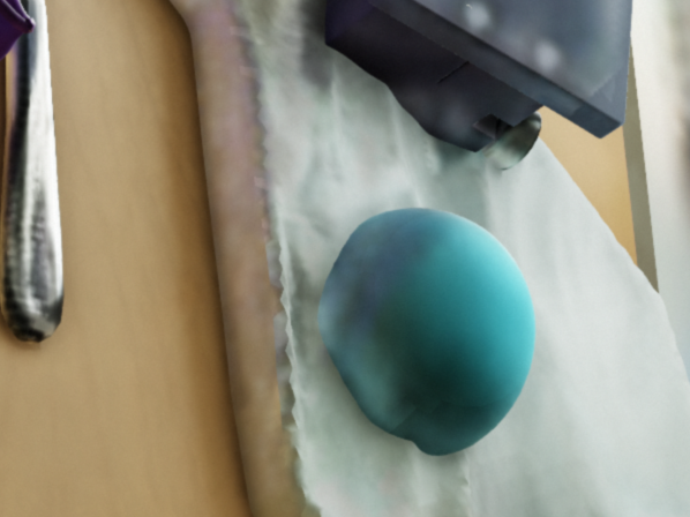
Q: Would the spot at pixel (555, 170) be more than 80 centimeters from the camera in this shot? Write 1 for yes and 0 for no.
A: 1
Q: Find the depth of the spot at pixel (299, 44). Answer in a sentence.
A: The depth is 109.1 centimeters.
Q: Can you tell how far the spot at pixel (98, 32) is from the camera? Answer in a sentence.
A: It's roughly 107.0 centimeters from the lens.
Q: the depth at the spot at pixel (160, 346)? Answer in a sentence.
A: It's 104.2 centimeters away.
